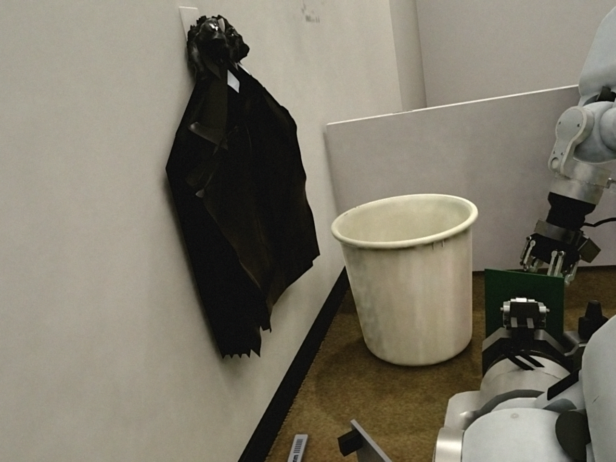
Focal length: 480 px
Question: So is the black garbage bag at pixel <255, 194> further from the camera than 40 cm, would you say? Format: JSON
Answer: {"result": true}

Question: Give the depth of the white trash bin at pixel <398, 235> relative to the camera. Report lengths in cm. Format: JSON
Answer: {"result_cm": 101}

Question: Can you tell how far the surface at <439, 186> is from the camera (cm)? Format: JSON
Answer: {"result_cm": 111}

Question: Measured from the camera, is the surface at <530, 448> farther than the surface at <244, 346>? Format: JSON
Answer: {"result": false}

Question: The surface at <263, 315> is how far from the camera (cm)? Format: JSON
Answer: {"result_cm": 59}

